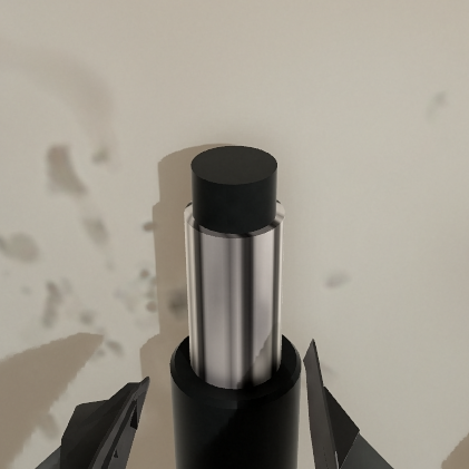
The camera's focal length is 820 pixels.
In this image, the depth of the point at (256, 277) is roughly twelve centimetres.
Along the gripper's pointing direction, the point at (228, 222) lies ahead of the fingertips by one centimetre.
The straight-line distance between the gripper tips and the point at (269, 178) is three centimetres.
